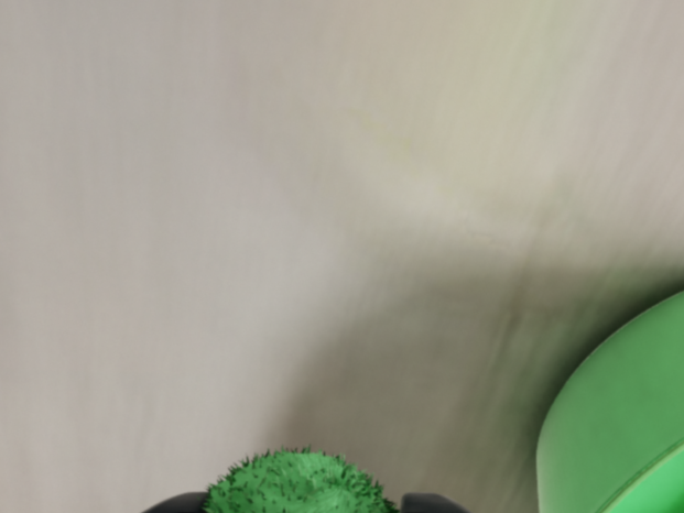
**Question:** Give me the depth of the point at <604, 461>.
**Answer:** 11.0 cm

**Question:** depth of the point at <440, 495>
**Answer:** 7.0 cm

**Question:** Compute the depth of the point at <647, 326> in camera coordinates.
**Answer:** 12.7 cm

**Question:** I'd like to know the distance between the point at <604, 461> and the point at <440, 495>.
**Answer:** 5.5 cm

